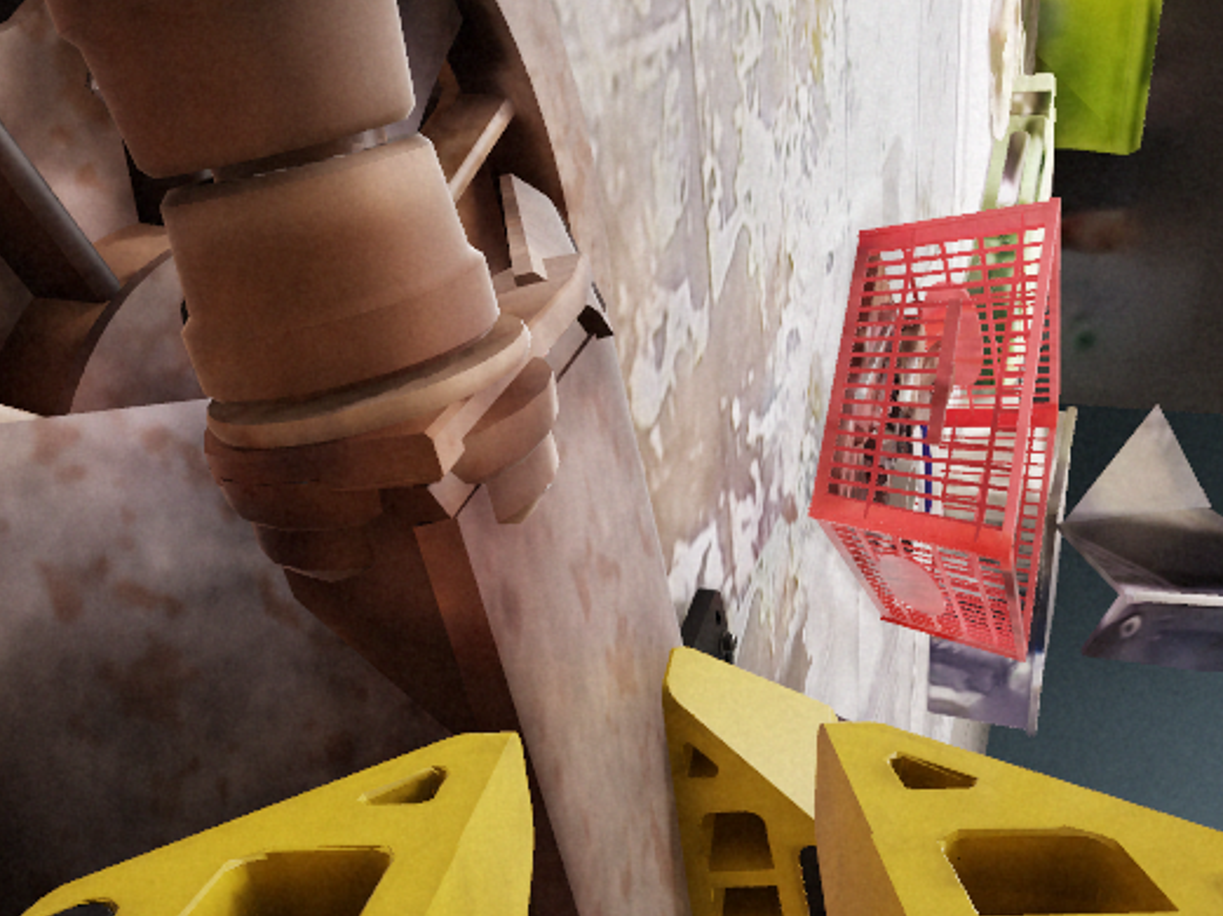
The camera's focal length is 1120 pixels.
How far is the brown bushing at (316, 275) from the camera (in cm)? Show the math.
True span ≈ 3.0 cm
Endpoints: (185, 305), (467, 241)
Span in the image = √((467 − 185)² + (305 − 241)²) = 289 px
Distance = focal length × true span / span in the image = 1120 × 3.0 / 289 = 11.6 cm
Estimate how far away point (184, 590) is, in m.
0.182
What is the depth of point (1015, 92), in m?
1.570
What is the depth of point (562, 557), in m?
0.143
